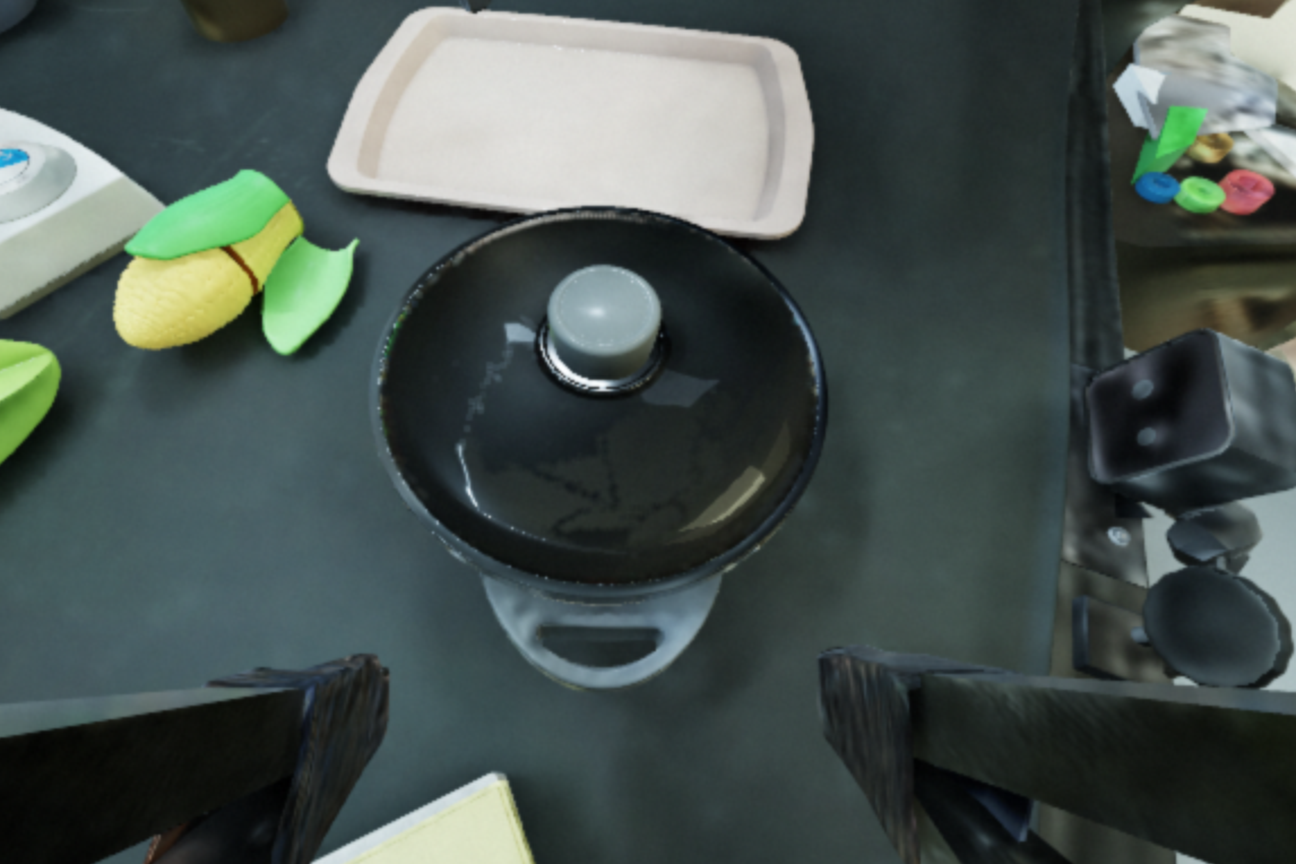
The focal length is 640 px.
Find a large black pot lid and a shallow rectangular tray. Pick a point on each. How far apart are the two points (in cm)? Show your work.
Large black pot lid: pixel (688, 363), depth ≈ 16.0 cm
Shallow rectangular tray: pixel (458, 111), depth ≈ 32.6 cm
Gap across the image ≈ 16.3 cm
Depth gap = 32.6 - 16.0 = 16.6 cm
Total distance = sqrt(gap across the image^2 + depth gap^2) = sqrt(16.3^2 + 16.6^2) = 23.3 cm
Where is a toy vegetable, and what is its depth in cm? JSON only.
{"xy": [288, 322], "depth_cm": 25.2}
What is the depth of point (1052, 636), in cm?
19.5
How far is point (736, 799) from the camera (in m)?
0.173
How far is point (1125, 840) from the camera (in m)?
0.170
